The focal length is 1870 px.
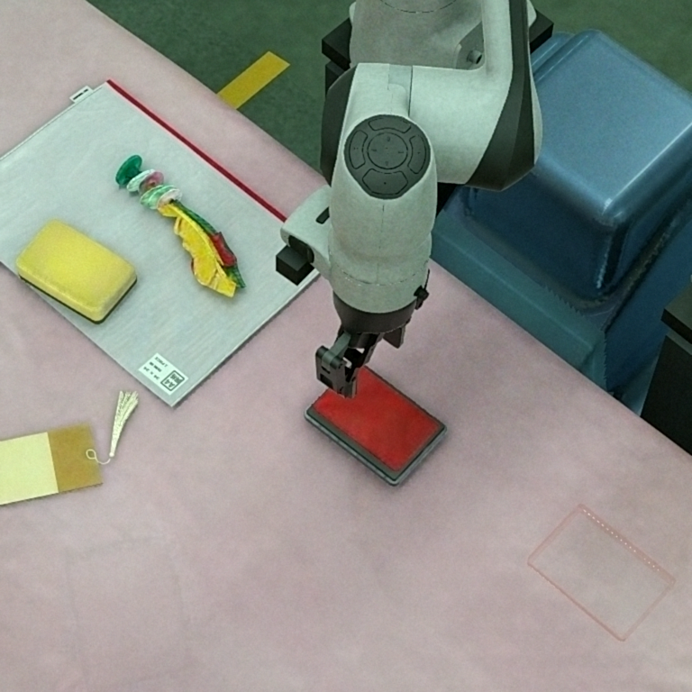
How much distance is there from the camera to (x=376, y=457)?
6.105 feet

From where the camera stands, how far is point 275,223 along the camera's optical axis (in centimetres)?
200.9

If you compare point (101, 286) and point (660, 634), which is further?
point (101, 286)

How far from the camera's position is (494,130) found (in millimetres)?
1543

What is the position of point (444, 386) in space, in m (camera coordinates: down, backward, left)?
(0.041, -1.920, -0.101)

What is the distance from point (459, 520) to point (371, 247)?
42.1 centimetres

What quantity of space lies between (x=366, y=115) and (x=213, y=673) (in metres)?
0.578

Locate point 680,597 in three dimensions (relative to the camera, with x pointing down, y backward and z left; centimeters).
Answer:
(24.3, -180.9, -32.3)

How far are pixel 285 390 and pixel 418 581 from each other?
0.247 m

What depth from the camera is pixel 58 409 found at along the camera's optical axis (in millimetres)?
1903

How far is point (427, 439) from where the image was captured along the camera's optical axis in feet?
6.136

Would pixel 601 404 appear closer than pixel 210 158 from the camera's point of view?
Yes

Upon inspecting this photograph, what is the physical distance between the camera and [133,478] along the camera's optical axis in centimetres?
186.5

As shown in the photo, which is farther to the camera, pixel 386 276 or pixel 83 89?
pixel 83 89

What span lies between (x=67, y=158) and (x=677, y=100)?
67.2cm

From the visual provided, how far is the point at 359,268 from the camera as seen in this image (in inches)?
61.46

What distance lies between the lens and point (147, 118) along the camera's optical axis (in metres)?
2.074
